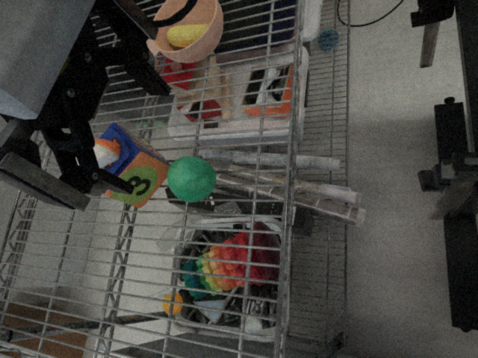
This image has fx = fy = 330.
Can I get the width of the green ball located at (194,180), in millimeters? The green ball located at (194,180) is roughly 64 mm across.
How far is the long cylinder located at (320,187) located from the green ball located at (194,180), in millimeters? The distance separating the long cylinder located at (320,187) and the green ball located at (194,180) is roughly 616 mm.
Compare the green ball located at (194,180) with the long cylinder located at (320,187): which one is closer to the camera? Of the green ball located at (194,180) and the long cylinder located at (320,187), the camera is closer to the green ball.
